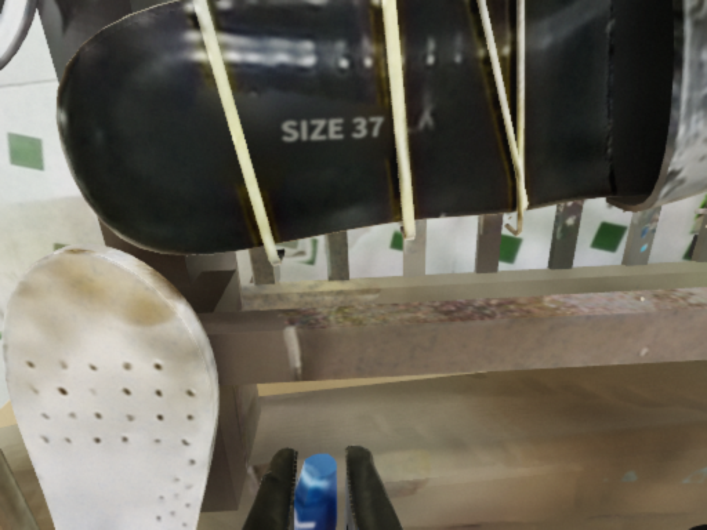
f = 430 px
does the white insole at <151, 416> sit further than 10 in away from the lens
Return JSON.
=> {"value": false}
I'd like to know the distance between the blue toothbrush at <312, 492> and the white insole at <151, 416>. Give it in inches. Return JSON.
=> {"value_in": 4.6}
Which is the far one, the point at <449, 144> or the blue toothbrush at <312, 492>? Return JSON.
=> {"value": "point at <449, 144>"}
